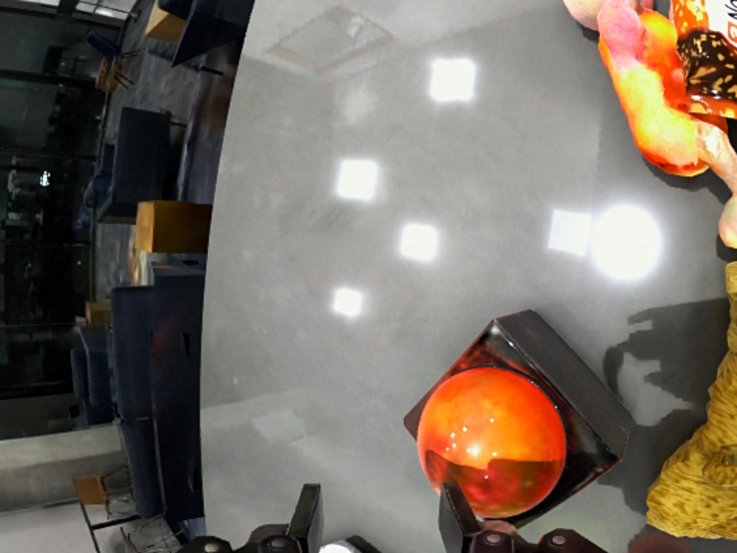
the box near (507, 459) distance along gripper axis - 2.4 cm
Gripper-view vertical move to point (642, 35) - up
point (642, 35) approach-axis distance ahead of gripper - 0.6 cm
TCP lateral offset to the box - 6.0 cm right
hand lateral shift for point (642, 35) - 14.3 cm right
